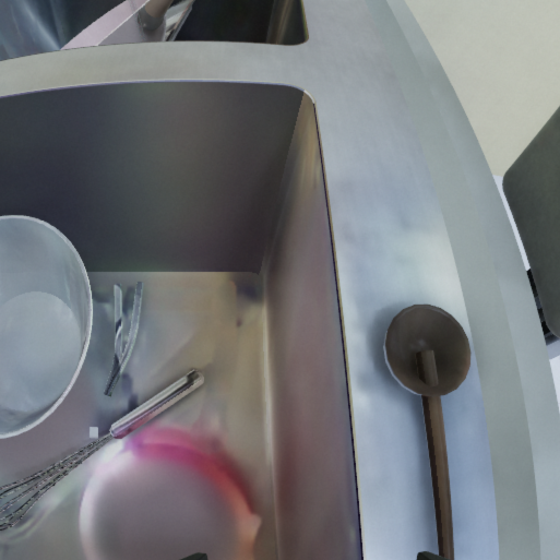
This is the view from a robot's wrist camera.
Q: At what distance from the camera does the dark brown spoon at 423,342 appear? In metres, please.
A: 0.195
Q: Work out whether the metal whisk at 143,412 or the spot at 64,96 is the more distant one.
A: metal whisk at 143,412
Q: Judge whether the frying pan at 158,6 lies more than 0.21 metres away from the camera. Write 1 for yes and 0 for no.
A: 1
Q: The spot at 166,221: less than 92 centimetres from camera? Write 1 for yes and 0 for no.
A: 1
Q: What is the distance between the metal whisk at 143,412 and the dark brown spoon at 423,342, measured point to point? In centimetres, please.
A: 33.6
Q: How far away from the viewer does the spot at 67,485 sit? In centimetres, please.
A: 38.3
